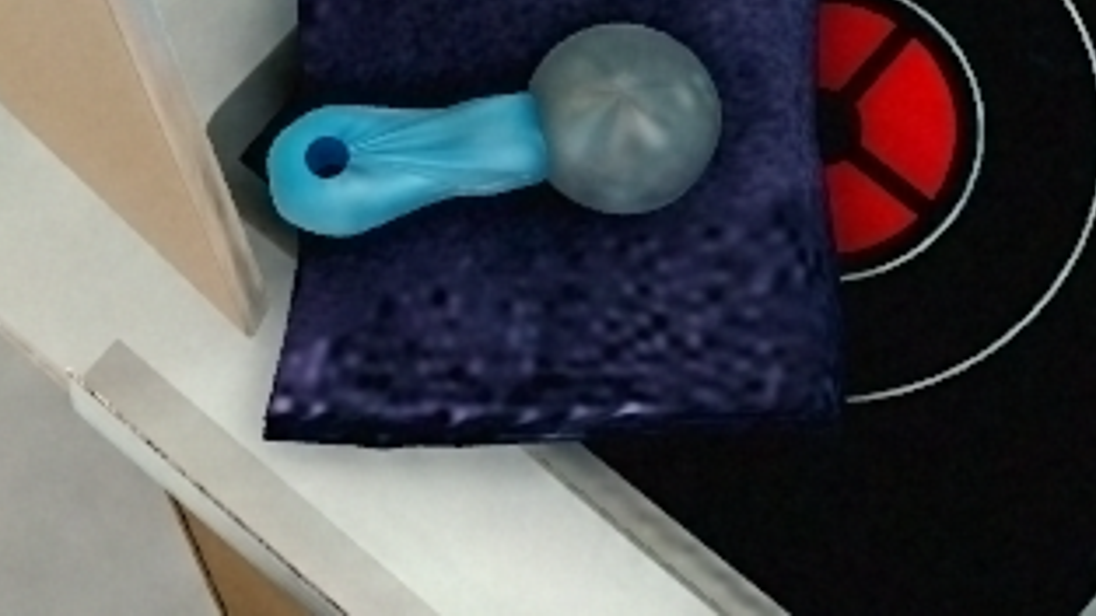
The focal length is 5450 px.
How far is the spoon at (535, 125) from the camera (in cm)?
101.3
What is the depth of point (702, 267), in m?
1.01
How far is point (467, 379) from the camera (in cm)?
100.6
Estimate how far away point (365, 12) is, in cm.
103.2
